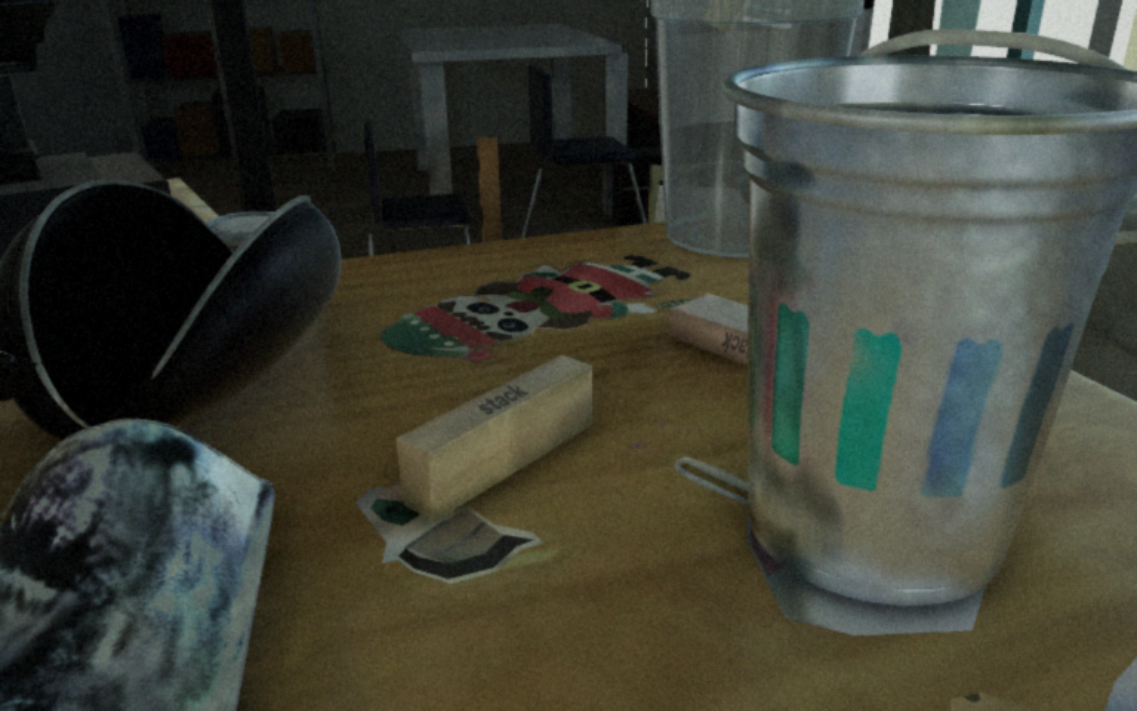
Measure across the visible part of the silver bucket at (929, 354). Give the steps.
Physical span ≈ 14.7 cm
Edges: (929, 55), (929, 604)
Span in the image = 604 - 55 = 549 px
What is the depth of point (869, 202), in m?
0.176
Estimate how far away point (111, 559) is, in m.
0.203
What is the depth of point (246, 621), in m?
0.196
